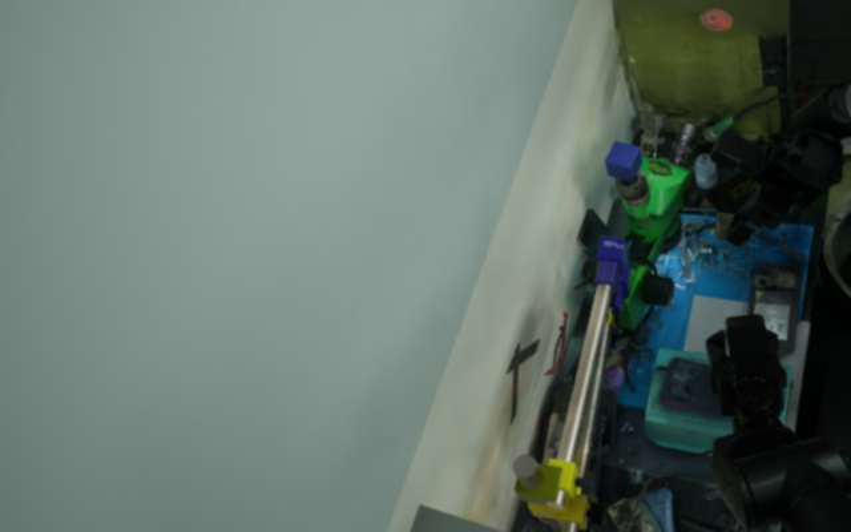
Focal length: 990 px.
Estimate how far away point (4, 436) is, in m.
0.631
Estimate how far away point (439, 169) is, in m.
1.161
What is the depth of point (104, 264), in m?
0.687
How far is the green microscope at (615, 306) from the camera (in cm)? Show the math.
True span ≈ 61.2 cm
Opposite edges: (549, 525), (661, 156)
Apparent span = sqrt((661 - 549)^2 + (525 - 156)^2) = 386 px
Depth = focal length * true span / apparent span = 990 * 61.2 / 386 = 157.0 cm
